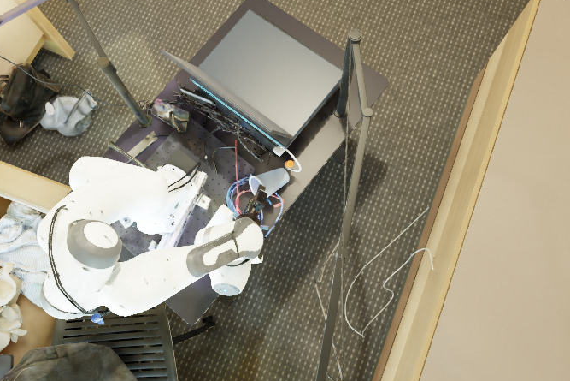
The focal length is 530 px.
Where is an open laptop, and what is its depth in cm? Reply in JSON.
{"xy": [239, 68], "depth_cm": 171.0}
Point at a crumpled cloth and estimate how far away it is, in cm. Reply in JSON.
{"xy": [55, 116], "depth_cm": 256.9}
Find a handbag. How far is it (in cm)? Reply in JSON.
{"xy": [15, 94], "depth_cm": 240.0}
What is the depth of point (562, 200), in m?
1.52
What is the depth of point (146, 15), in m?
2.78
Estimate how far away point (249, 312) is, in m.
2.26
